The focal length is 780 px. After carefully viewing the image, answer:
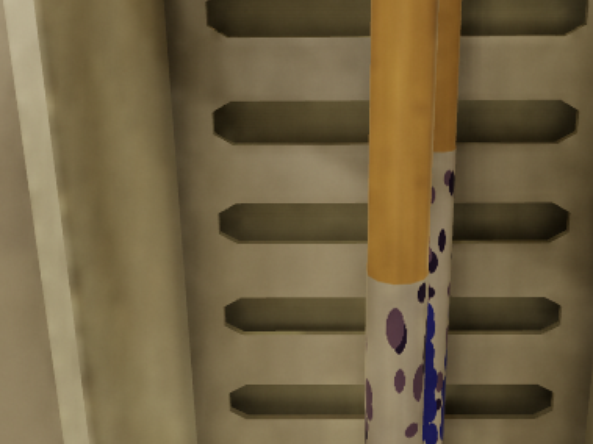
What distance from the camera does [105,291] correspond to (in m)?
0.115

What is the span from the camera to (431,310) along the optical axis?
142 mm

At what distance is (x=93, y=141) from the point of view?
0.108 metres

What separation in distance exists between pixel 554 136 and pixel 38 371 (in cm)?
11.3

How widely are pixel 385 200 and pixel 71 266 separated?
1.96 inches

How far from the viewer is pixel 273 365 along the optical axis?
155 mm

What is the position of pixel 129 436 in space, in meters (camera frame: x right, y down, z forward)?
(-0.026, 0.034, 0.126)

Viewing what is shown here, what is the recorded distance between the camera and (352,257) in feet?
0.481

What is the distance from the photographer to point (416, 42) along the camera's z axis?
67 millimetres

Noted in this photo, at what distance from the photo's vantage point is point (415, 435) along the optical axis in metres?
0.082

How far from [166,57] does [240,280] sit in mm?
44

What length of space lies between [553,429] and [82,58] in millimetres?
115

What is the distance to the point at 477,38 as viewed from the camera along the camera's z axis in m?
0.132

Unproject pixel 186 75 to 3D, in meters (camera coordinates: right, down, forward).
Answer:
(-0.019, -0.026, 0.137)

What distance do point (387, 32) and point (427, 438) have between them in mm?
104

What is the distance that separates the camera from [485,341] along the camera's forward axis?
0.151 m

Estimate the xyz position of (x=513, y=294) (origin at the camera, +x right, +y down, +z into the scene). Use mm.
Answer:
(41, 14, 147)

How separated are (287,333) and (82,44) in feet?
0.236
